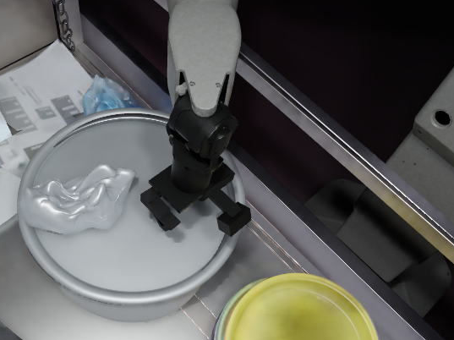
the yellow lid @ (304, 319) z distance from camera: 860 mm.
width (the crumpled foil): 87 mm.
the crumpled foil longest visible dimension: 170 mm.
